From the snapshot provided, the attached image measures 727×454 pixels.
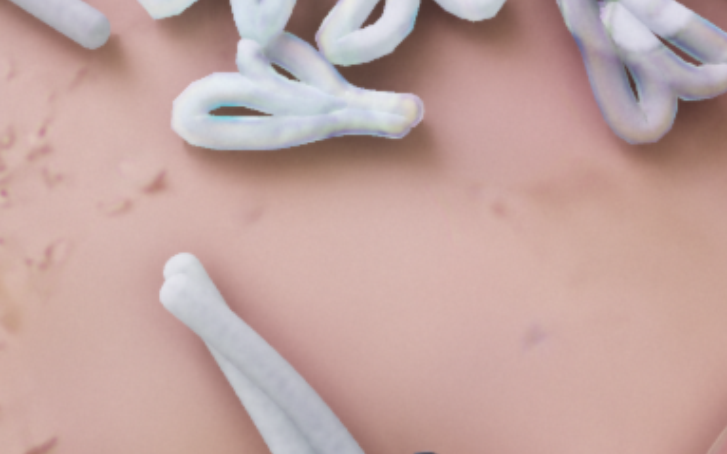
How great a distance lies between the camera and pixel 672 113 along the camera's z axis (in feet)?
0.493

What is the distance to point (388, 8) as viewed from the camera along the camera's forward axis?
14.5 centimetres

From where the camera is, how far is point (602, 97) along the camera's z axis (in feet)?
0.495

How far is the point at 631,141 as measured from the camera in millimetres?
153

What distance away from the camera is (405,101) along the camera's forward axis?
144 millimetres

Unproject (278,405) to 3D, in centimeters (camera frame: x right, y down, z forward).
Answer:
(-1.6, 3.2, 14.0)

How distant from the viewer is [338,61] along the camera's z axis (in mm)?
144

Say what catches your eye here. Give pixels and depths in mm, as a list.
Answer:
- white looped petal (302, 99): 140 mm

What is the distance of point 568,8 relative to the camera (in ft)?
0.488

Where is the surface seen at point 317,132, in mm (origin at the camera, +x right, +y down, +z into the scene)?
(-9, -18, 142)

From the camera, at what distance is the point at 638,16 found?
5.86 inches
